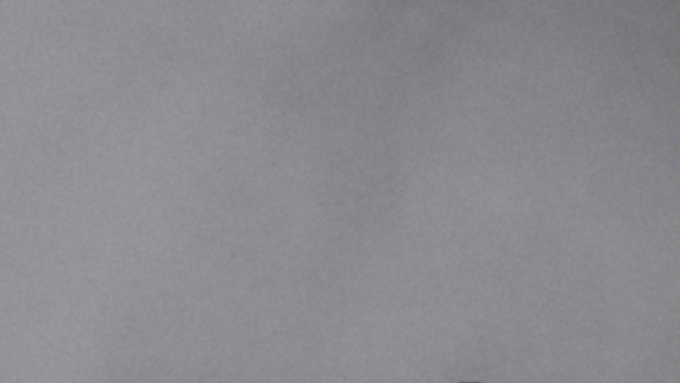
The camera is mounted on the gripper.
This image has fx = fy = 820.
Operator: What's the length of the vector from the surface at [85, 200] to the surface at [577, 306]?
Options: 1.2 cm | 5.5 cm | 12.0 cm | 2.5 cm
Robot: 12.0 cm
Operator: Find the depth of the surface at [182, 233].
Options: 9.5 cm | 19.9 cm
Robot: 19.9 cm
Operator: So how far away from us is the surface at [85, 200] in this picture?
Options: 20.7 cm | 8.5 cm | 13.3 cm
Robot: 20.7 cm
